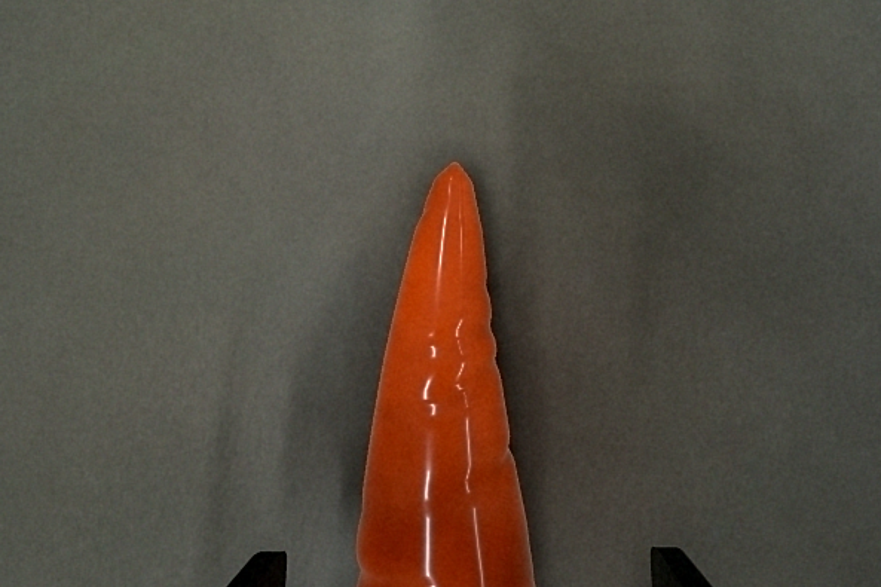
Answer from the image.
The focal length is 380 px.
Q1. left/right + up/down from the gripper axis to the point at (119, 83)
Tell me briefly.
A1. Go 11.9 centimeters to the left and 13.6 centimeters up.

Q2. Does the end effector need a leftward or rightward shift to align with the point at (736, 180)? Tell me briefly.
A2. The point at (736, 180) is positioned to the gripper's right.

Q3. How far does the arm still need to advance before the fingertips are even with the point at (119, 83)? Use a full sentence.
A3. The gripper's remaining advance to be level with the point at (119, 83) is 1.7 centimeters.

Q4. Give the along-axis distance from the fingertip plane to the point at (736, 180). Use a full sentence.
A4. Depth-wise, along the approach, the point at (736, 180) lies in front of the fingers by 2.1 centimeters.

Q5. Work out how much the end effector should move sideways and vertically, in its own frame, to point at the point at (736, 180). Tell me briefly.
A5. Go 8.9 centimeters to the right and 10.3 centimeters up.

